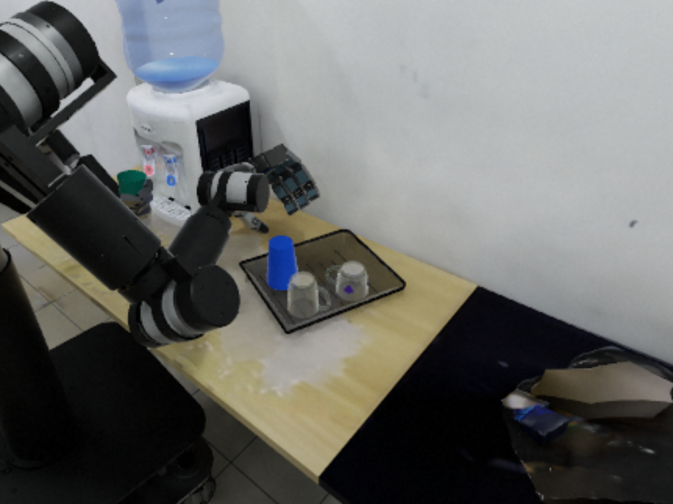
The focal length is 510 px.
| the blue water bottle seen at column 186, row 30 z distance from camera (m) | 1.116 |
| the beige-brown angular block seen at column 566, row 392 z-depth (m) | 0.892 |
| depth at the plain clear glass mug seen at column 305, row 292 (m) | 1.085 |
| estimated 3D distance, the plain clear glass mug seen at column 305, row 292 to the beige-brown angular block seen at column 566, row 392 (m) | 0.499 |
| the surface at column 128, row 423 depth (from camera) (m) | 1.302 |
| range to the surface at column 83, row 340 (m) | 1.520 |
